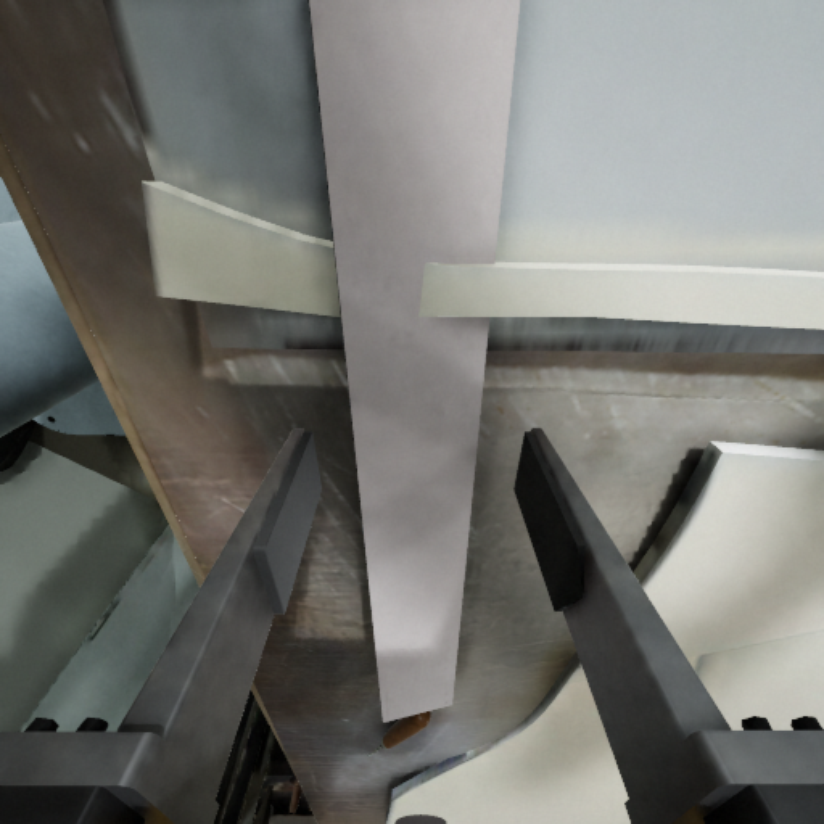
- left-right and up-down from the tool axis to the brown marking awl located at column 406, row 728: left: 0.007 m, down: 0.289 m
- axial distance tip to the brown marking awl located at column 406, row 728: 0.015 m
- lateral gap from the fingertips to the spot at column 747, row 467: right: 0.146 m
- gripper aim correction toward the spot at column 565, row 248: right: 0.045 m, up: 0.073 m
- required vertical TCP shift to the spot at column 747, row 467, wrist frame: down: 0.017 m
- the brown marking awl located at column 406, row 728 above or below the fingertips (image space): below
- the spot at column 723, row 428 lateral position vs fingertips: right: 0.141 m
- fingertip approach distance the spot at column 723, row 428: 0.030 m
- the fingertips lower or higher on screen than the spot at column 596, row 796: higher
